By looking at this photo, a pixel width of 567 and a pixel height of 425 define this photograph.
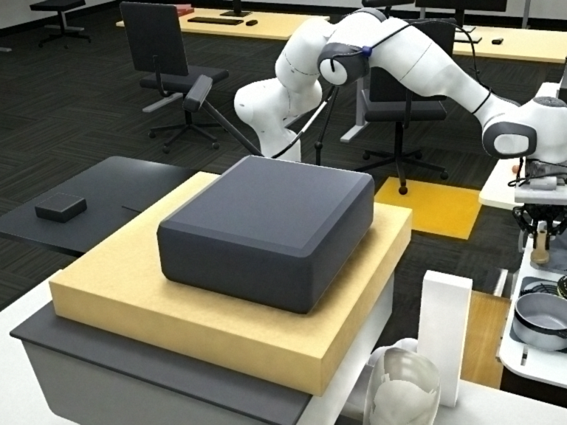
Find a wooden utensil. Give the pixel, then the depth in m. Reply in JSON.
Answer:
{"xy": [544, 254], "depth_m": 1.448}

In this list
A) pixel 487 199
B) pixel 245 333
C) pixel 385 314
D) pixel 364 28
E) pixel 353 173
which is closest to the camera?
pixel 245 333

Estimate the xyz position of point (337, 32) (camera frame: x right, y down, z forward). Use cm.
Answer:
(12.1, -40.2, 141.3)

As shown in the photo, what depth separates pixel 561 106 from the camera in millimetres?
1320

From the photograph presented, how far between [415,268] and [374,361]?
2.28m

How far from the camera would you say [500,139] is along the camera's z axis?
1359 millimetres

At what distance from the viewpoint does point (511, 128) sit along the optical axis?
1.35 metres

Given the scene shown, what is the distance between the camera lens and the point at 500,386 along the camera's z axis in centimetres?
131.7

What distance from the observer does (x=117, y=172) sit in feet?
7.82

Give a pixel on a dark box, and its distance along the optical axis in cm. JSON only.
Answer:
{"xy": [274, 235], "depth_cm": 59.1}

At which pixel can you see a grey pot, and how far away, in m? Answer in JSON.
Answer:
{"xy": [537, 311], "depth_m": 1.356}

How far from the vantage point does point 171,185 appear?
2262mm

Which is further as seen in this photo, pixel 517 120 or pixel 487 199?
pixel 487 199

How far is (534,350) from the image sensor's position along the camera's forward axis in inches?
49.83

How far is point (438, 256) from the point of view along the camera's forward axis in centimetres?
320.2

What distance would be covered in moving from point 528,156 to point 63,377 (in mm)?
1094

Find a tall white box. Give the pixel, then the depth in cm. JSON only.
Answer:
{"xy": [455, 295], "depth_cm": 77.4}

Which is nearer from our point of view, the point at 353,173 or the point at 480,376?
the point at 353,173

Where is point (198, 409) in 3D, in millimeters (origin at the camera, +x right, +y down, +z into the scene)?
(-78, 182, 584)

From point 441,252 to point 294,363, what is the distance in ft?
9.16

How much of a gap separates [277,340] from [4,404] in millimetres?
531
